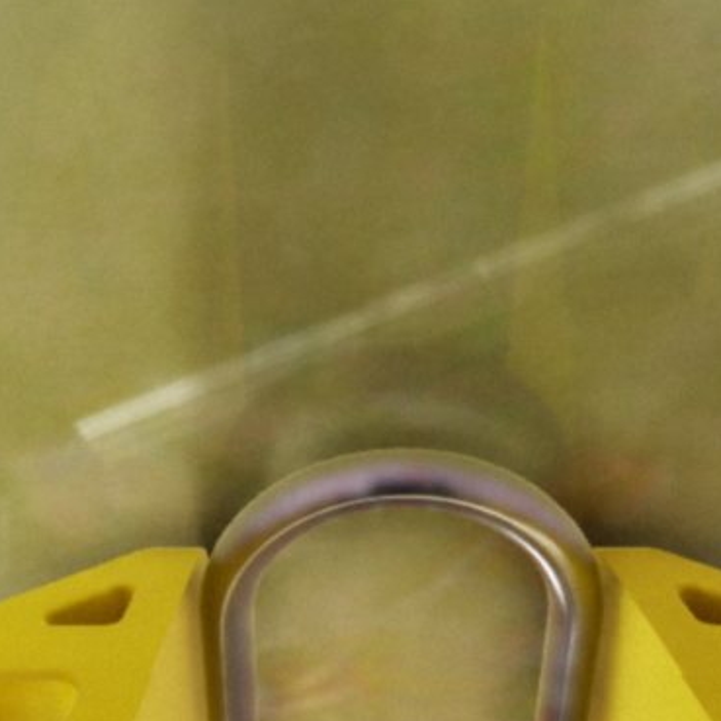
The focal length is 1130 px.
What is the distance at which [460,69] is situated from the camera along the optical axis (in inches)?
2.75

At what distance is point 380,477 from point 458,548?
1.8cm

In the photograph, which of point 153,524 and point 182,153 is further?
point 153,524

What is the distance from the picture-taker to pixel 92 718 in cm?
6.6

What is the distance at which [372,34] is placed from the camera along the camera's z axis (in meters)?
0.068

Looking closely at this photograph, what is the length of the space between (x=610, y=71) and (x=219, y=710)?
0.187ft

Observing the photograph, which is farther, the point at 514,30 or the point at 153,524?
the point at 153,524

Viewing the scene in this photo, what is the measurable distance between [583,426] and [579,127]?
25 mm

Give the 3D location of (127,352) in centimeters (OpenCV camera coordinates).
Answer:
(-1.7, -0.1, 8.3)

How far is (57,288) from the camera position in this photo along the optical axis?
0.260ft

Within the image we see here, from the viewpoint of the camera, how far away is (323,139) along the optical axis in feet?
0.238

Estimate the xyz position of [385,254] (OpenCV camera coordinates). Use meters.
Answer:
(0.002, -0.007, 0.078)

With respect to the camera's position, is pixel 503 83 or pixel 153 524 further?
pixel 153 524

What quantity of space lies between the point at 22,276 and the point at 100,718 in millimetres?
30

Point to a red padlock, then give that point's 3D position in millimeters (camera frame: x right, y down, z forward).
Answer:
(245,542), at (-8, 13, 82)

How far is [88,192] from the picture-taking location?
0.075m

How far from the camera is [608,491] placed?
0.300ft

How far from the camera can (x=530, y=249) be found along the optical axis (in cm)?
7.8
